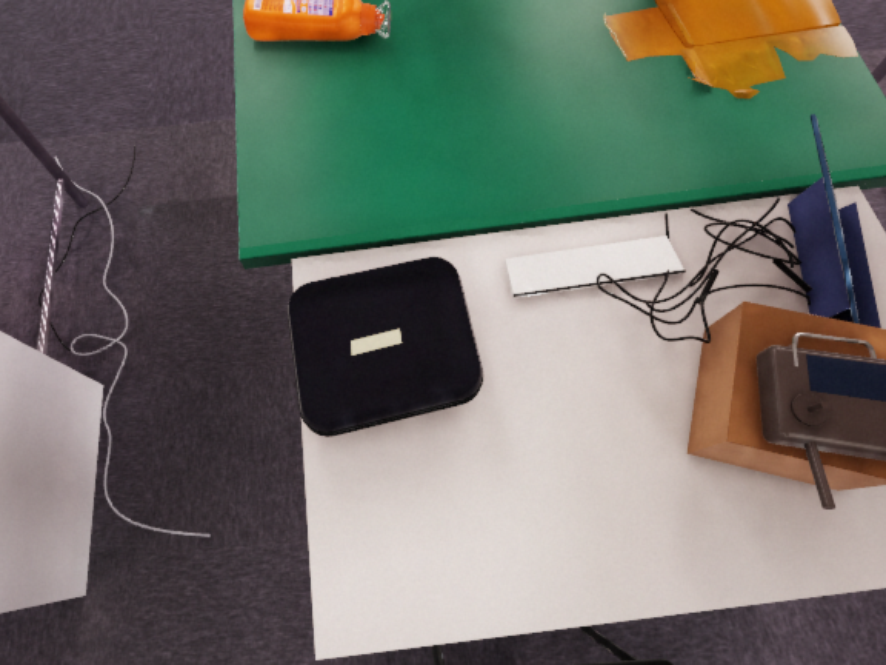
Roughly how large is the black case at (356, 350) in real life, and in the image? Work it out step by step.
Real span ≈ 26.7 cm
Edge pixels: (294, 366), (470, 323)
Span in the image = √((470 − 294)² + (366 − 323)²) = 181 px
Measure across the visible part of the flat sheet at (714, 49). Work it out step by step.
Real span ≈ 43.4 cm
Edge pixels: (619, 49), (856, 49)
Span in the image = 856 − 619 = 237 px
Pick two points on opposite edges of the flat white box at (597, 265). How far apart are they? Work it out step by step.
Real span ≈ 28.3 cm
Edge pixels: (507, 278), (676, 254)
Span in the image = √((676 − 507)² + (278 − 254)²) = 171 px
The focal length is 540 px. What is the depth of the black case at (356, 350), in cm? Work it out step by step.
Distance from the camera = focal length × real span / span in the image = 540 × 26.7 / 181 = 79.7 cm
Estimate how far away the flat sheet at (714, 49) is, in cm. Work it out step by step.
Distance from the camera = focal length × real span / span in the image = 540 × 43.4 / 237 = 98.9 cm
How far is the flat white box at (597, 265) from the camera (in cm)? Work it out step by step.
Distance from the camera = focal length × real span / span in the image = 540 × 28.3 / 171 = 89.4 cm
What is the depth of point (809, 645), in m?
1.303
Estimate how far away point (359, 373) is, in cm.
77.4
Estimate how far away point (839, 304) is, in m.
0.815
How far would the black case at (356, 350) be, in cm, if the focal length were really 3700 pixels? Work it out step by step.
Distance from the camera = focal length × real span / span in the image = 3700 × 26.7 / 181 = 545.8 cm
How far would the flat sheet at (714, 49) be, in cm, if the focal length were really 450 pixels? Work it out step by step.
Distance from the camera = focal length × real span / span in the image = 450 × 43.4 / 237 = 82.4 cm
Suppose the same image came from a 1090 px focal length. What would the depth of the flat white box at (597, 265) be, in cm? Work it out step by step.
Distance from the camera = focal length × real span / span in the image = 1090 × 28.3 / 171 = 180.4 cm
